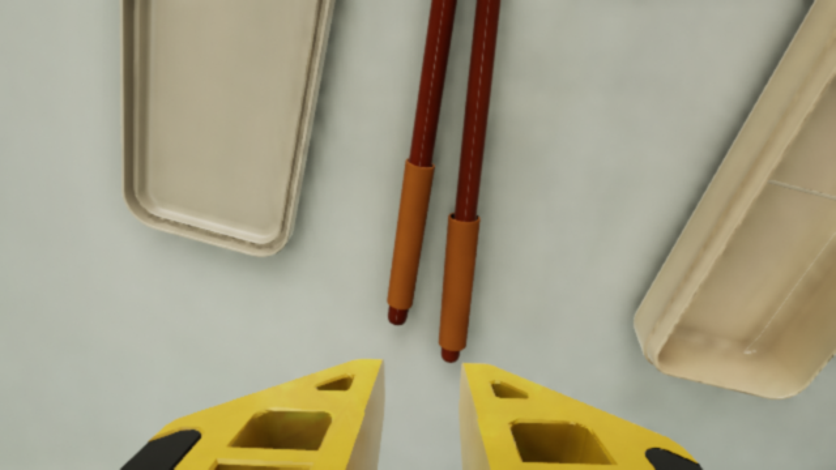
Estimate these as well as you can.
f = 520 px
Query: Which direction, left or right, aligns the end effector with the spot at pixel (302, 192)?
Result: Left
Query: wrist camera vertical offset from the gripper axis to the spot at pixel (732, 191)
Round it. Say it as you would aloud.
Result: One centimetre up
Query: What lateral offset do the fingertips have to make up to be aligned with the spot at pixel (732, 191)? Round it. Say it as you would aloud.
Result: Eight centimetres to the right
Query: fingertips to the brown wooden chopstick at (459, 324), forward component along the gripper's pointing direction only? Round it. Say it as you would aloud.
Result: Seven centimetres
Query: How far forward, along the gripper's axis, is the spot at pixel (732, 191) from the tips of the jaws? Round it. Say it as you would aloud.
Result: Six centimetres
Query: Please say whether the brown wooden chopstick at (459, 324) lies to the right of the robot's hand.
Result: Yes
